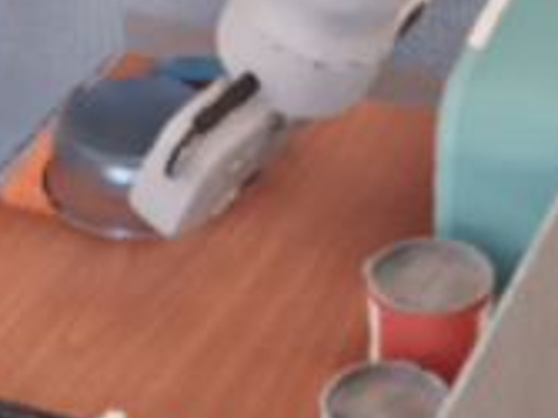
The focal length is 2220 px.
Question: How far is point 345,416 from where the picture was taken in feet?
Answer: 3.7 feet

Question: What is the distance between the camera and point 285,85 in feet?
Answer: 3.8 feet

Question: is the orange towel located at 31,175 closer than 3 feet to the camera
Return a boolean.
Answer: false

Question: In this picture, how far from the camera is point 21,31 in feet?
Answer: 5.7 feet

